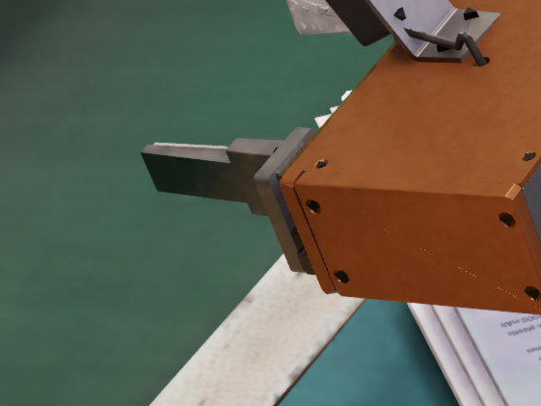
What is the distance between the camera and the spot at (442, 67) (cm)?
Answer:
79.7
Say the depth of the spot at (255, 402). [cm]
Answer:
94.9
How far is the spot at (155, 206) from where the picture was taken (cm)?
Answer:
103.8
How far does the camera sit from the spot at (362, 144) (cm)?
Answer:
77.5
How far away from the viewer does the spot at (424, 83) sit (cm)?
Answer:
79.2
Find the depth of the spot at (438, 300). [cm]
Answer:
76.8
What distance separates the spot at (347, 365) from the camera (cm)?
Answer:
96.3
